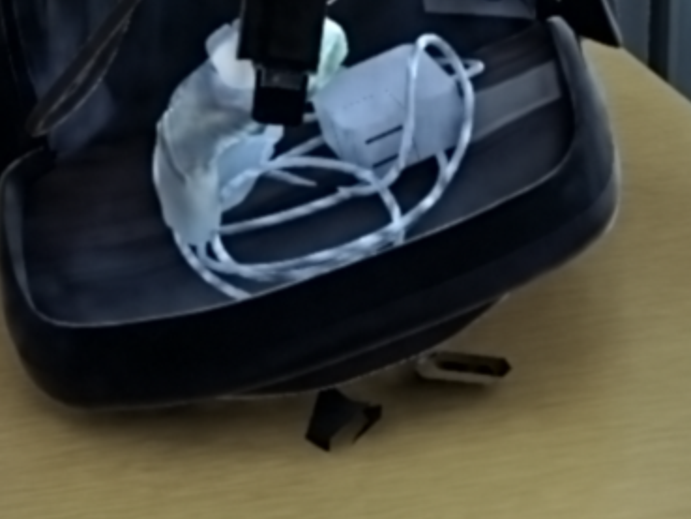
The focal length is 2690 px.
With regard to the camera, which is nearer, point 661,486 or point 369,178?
point 661,486

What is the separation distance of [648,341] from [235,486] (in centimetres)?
22.4

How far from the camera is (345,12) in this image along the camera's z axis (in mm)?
1312

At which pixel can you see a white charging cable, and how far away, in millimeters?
[375, 186], 1168 millimeters

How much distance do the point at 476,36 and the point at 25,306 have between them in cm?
30.4

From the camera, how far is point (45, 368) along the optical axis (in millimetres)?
1117

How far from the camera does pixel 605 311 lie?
1.224m

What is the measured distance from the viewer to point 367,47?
1.326m

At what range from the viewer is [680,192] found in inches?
53.77

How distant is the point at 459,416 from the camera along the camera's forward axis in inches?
44.21

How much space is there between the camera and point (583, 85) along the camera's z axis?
1.180 m

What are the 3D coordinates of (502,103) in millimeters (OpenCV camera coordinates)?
(71, -70, 1213)

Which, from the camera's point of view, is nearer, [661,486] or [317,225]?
[661,486]

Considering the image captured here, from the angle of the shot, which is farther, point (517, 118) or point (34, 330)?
point (517, 118)

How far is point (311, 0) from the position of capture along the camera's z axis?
1069 mm

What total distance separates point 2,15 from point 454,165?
245 mm

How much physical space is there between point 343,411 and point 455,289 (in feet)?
0.247

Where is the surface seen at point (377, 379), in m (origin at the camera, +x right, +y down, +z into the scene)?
(0.014, 0.052, 1.159)
